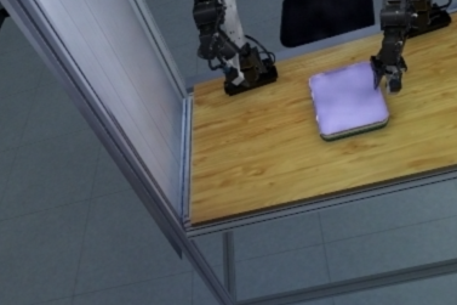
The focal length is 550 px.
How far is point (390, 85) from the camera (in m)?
1.625
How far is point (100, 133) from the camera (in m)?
1.356
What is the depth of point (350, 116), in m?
1.731
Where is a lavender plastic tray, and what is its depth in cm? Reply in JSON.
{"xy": [364, 106], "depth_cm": 174.0}
